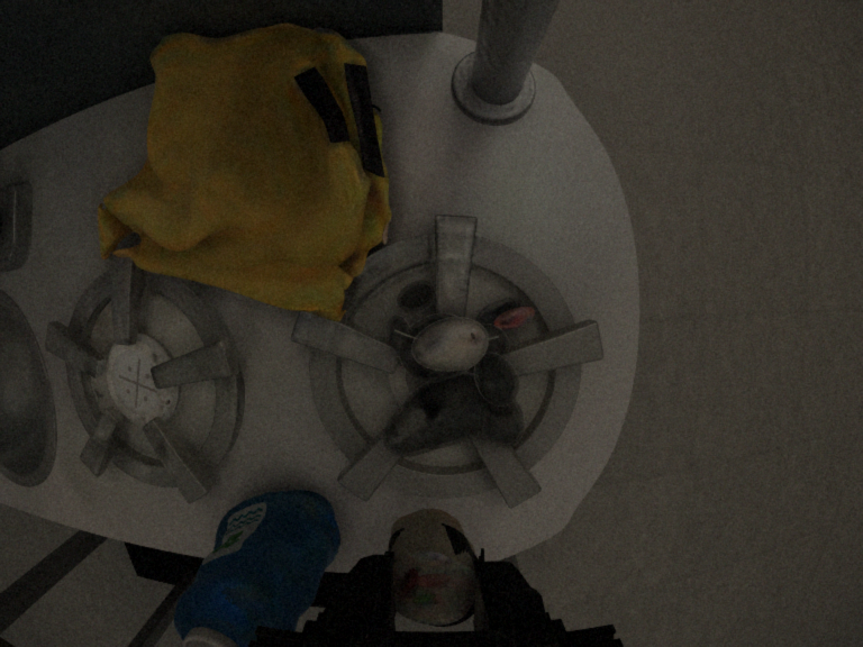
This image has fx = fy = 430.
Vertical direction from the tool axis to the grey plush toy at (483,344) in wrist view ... Up
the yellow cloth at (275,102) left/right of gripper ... Left
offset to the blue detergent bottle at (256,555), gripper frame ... Left 7.2 cm / down 1.1 cm / forward 1.6 cm
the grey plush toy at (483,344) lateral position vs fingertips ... Right 2.0 cm
